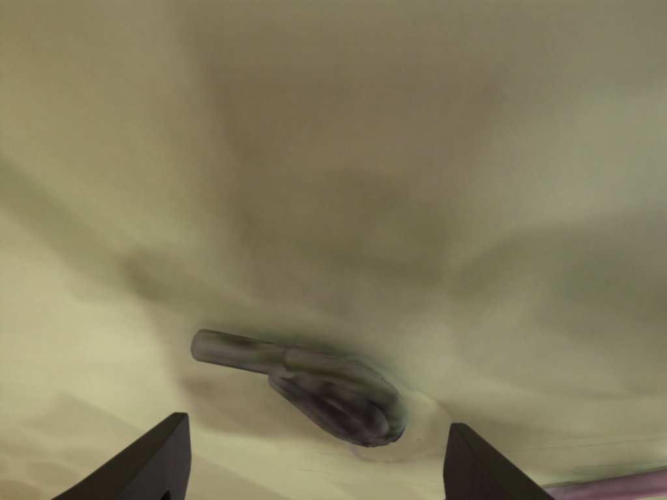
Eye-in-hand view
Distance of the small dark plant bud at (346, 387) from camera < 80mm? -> no
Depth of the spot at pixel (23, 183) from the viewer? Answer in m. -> about 0.088m
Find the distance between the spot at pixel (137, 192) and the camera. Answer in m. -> about 0.086m
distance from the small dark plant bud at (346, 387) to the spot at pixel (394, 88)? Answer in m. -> about 0.066m
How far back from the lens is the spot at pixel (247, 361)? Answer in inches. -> about 4.3in
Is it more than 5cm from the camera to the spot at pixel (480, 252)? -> yes
